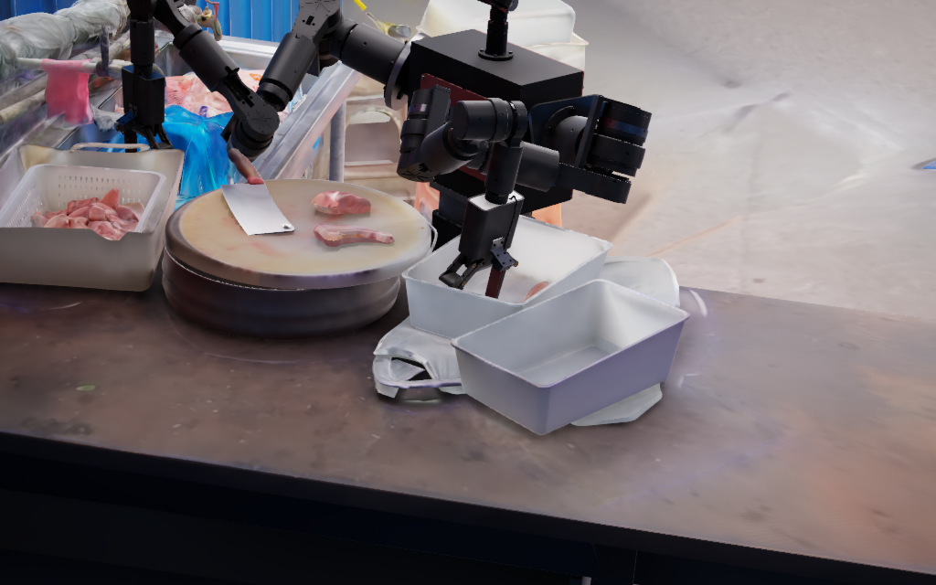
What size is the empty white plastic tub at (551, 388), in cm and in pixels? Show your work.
Actual span ≈ 35.5 cm
Opposite edges: (473, 397), (681, 309)
Span in pixels = √((681 − 473)² + (397 − 309)²) = 226 px
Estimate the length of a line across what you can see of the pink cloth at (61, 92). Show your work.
Actual span ≈ 9.0 cm
Opposite edges: (44, 94), (88, 91)
Span in pixels = √((88 − 44)² + (94 − 91)²) = 44 px
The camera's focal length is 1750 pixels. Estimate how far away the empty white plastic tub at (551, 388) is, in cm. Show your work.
Distance = focal length × actual span / span in pixels = 1750 × 35.5 / 226 = 274.9 cm
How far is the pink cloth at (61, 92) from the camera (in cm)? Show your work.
Distance = focal length × actual span / span in pixels = 1750 × 9.0 / 44 = 358.0 cm
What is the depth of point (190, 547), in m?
2.58
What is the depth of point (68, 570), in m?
2.65
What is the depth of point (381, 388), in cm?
265.3
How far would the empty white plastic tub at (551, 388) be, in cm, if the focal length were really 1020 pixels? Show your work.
Distance = focal length × actual span / span in pixels = 1020 × 35.5 / 226 = 160.2 cm
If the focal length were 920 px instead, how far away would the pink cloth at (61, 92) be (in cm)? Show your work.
Distance = focal length × actual span / span in pixels = 920 × 9.0 / 44 = 188.2 cm
